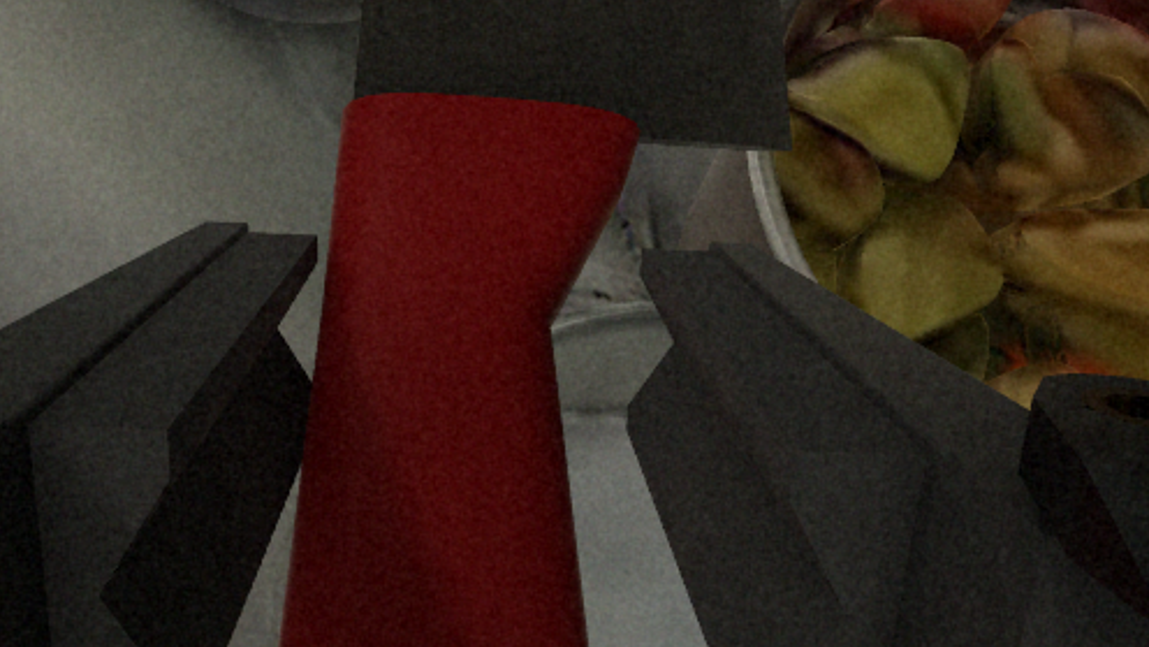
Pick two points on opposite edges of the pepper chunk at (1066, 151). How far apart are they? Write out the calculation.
True size ~ 2.5 cm
Opposite edges: (1051, 77), (1077, 203)
Apparent size = sqrt((1077 - 1051)**2 + (203 - 77)**2) = 129 px
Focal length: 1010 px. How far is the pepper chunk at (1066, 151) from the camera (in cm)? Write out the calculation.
Depth = focal length * true size / apparent size = 1010 * 2.5 / 129 = 19.6 cm
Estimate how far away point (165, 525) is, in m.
0.069
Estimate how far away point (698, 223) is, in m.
0.233
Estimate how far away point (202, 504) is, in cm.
7.5
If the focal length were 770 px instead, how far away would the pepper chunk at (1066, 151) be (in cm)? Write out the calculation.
Depth = focal length * true size / apparent size = 770 * 2.5 / 129 = 14.9 cm
